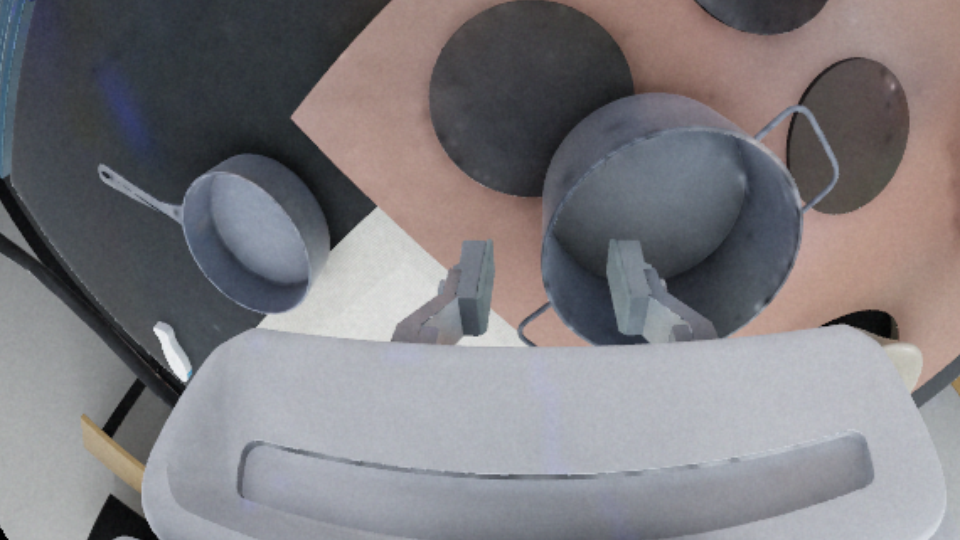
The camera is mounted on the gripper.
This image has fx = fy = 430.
TCP advance needed to reach the gray pan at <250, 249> (mm) ... 99
distance, fingertips to the surface at <480, 199> (mm) ... 70
the gray pan in-plane fingertip correction (mm) ... left: 238 / down: 67
L/R of the surface at <913, 140> w.r.t. gripper ... right
Wrist camera up/down from the gripper axis toward the surface at <913, 140> ... up
